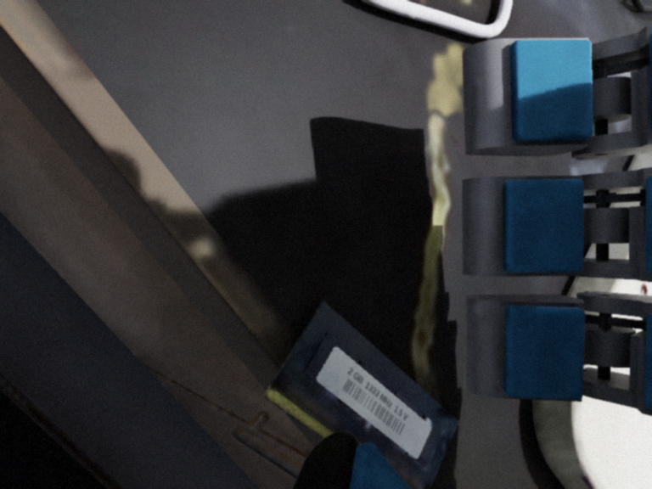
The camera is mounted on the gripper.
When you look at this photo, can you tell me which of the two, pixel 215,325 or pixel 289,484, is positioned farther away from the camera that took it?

Pixel 289,484

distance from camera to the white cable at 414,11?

Approx. 6.2 in

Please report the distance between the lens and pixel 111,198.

Approx. 5.1 in

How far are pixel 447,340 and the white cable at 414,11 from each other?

Approx. 4.4 in

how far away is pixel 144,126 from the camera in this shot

Approx. 4.4 in

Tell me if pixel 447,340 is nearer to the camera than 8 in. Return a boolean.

True

